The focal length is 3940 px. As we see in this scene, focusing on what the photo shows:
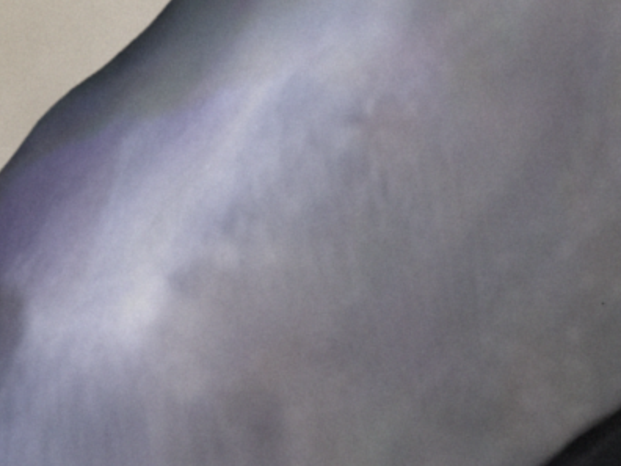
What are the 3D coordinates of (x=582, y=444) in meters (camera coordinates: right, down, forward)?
(0.036, 0.028, 0.516)

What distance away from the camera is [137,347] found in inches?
19.57

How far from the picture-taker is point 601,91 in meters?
0.517

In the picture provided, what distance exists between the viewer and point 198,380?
493 mm

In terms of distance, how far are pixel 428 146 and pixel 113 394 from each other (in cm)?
5.2

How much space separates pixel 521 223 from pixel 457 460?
0.032 m

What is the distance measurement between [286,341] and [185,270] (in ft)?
0.055

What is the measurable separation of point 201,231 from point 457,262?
0.033m

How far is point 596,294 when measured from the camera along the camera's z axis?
0.516 m

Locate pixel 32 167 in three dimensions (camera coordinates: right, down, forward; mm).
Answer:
(-38, -9, 536)

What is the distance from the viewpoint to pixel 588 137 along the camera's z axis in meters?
0.515

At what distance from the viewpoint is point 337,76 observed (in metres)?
0.511

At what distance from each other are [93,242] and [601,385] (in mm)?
69

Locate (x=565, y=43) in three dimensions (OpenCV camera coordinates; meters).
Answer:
(0.033, -0.025, 0.516)

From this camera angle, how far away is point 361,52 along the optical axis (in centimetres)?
51.2

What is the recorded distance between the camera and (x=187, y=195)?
509 millimetres

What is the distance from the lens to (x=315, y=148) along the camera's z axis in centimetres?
50.7

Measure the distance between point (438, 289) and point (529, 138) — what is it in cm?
2.4
